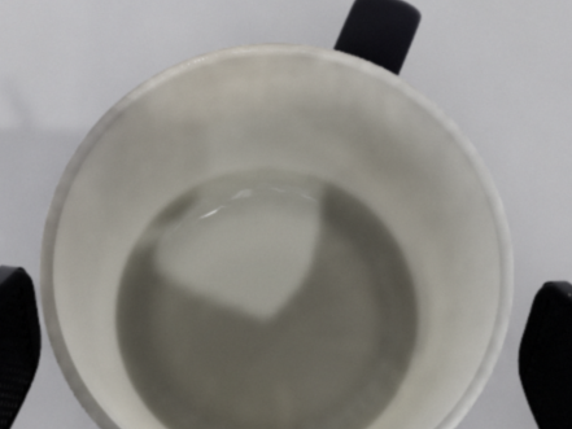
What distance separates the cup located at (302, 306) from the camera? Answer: 18.6cm
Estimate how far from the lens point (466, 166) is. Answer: 11.3cm
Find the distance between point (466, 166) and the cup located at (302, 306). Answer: 8.6cm
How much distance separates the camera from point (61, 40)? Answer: 21.3cm
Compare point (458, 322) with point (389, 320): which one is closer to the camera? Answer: point (458, 322)
